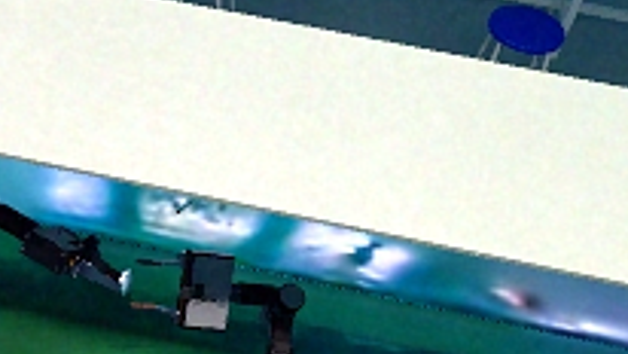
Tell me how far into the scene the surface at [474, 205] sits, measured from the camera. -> 102 centimetres
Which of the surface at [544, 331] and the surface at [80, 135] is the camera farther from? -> the surface at [544, 331]
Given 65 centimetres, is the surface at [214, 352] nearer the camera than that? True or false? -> false
